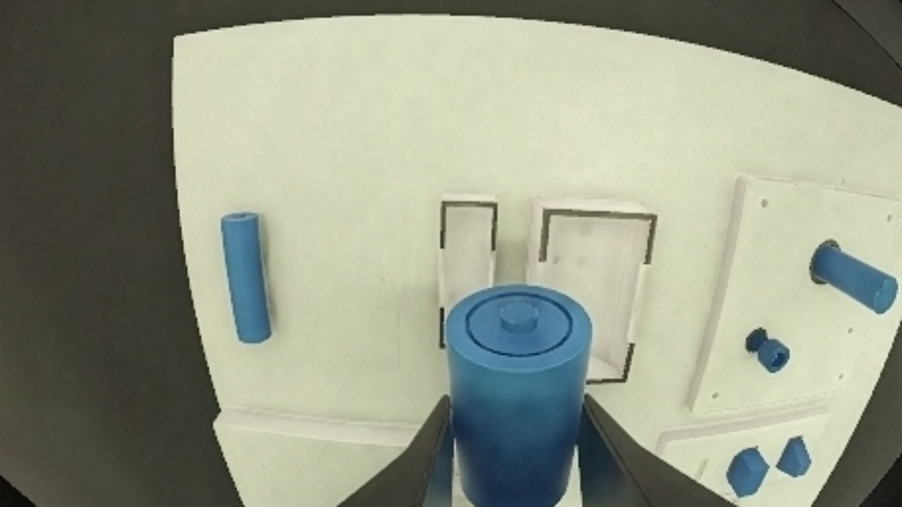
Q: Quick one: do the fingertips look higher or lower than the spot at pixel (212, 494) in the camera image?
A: Higher
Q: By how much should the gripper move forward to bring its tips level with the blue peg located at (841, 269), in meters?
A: 0.039 metres
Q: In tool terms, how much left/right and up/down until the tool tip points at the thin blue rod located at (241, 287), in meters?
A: Left by 0.098 metres / up by 0.025 metres
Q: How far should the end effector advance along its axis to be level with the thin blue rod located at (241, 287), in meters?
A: 0.041 metres
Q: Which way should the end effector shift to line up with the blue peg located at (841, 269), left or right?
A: Right
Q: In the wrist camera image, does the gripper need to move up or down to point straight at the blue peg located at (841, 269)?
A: Up
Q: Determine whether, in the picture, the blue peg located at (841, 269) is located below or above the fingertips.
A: Above
